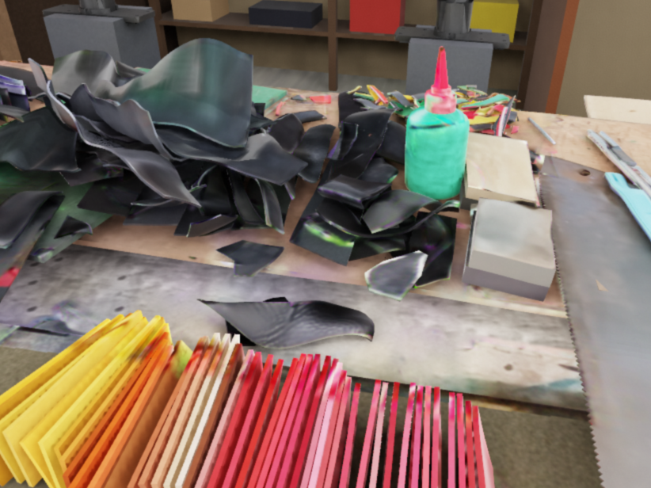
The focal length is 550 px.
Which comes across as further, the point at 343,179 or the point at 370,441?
the point at 343,179

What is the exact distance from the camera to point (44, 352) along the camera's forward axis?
0.388 meters

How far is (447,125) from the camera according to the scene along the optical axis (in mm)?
433

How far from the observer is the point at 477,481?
26.9 cm

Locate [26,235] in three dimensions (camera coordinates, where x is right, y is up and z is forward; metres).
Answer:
(-0.216, 0.007, 0.419)

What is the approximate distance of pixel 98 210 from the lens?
1.426 ft

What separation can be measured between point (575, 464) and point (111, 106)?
16.72 inches

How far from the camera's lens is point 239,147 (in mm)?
460

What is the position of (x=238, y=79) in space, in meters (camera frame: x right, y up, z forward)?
(-0.076, 0.145, 0.481)

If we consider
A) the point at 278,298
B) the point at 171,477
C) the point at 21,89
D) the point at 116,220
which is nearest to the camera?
the point at 171,477

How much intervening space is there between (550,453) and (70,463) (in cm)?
25.1

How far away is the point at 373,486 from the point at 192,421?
0.324ft

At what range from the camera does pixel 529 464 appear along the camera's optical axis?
1.003ft

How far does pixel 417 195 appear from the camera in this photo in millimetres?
426

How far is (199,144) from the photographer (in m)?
0.457

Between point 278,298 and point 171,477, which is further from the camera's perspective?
point 278,298

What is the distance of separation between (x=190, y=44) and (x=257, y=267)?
228mm

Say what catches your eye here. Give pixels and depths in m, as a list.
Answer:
- black strip (335, 214): 0.427 m
- silver utility knife (637, 173): 0.494 m
